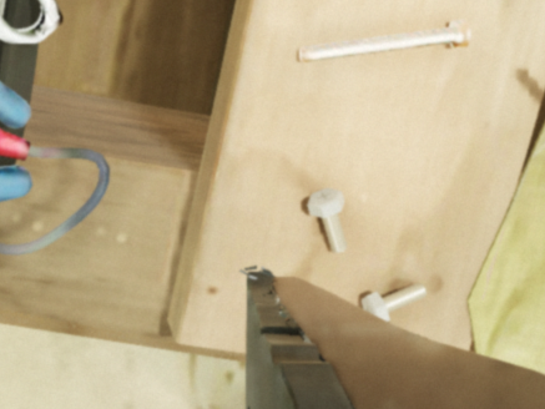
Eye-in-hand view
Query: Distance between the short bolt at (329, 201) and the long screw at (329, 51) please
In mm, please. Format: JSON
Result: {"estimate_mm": 43}
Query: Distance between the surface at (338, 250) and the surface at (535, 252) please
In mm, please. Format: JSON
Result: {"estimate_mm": 72}
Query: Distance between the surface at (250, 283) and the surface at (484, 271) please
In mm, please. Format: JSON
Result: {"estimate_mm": 274}
